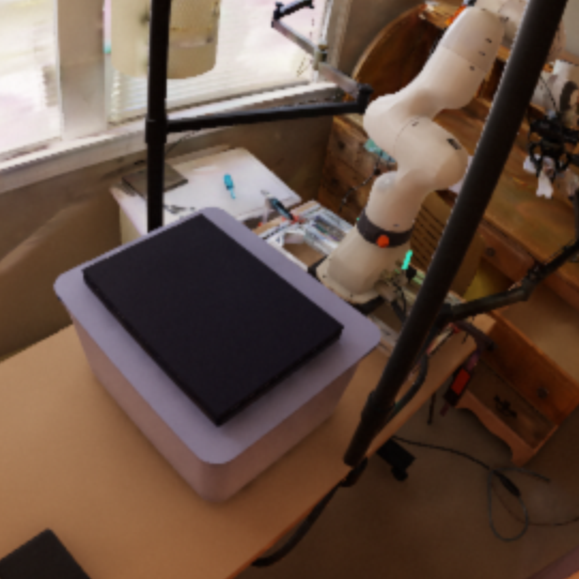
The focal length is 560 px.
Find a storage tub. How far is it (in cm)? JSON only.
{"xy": [127, 377], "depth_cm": 77.2}
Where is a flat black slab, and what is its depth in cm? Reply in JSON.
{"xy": [199, 321], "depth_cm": 83.0}
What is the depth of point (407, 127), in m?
1.037
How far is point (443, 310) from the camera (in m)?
0.960
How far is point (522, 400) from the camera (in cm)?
170.7
